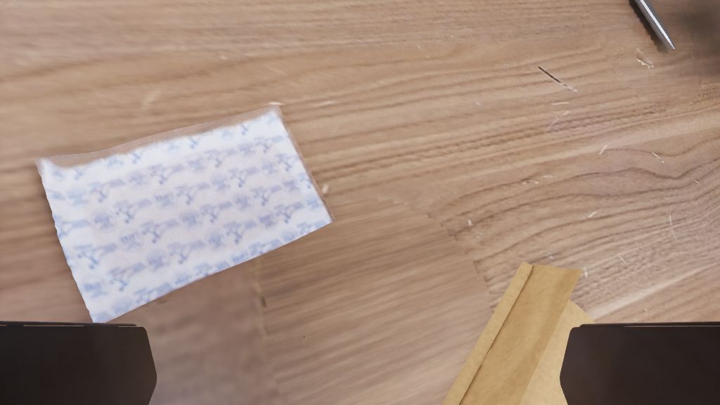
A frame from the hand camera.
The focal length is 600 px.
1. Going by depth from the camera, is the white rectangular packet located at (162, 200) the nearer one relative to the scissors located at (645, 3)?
yes
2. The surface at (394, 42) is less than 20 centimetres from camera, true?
no
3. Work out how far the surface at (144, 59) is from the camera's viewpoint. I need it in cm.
29.4
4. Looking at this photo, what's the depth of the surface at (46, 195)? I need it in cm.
24.1
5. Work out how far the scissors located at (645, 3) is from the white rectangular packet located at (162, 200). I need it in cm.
45.8
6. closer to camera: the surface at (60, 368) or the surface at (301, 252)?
surface at (60, 368)
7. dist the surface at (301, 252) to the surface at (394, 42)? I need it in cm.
15.8
